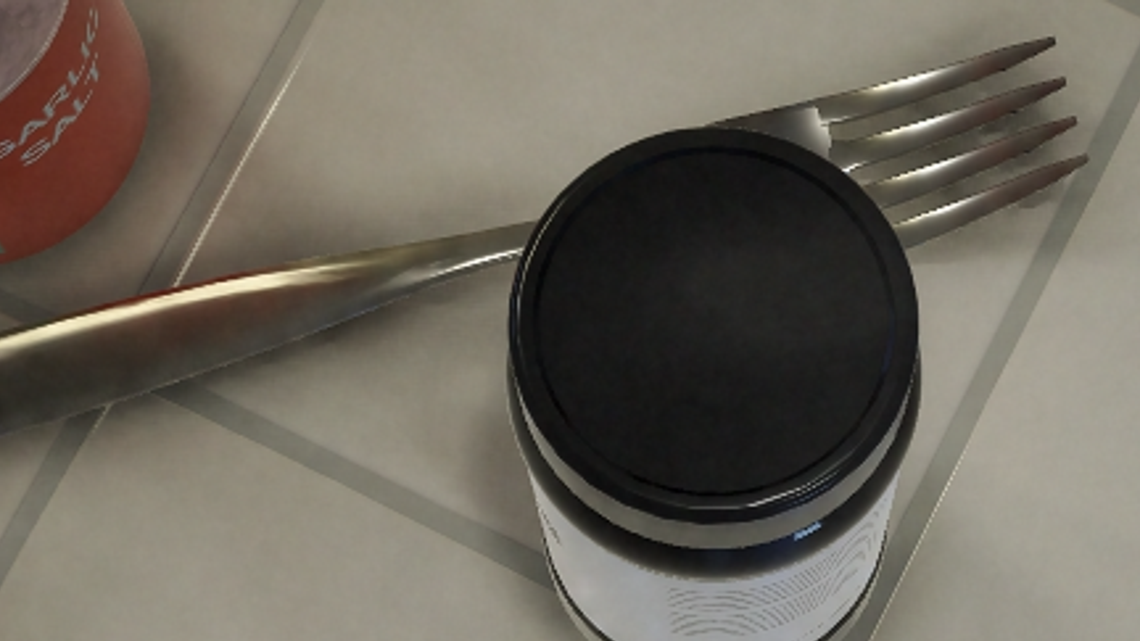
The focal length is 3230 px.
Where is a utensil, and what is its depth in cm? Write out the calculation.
Pixel: (127, 365)
Edge pixels: (208, 280), (232, 361)
Apparent size = √((232 − 208)² + (361 − 280)²) = 84 px
Real size ≈ 1.1 cm
Distance = focal length × real size / apparent size = 3230 × 1.1 / 84 = 42.3 cm
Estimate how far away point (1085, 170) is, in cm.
44.1
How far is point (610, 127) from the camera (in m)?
0.44
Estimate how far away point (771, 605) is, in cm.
36.9
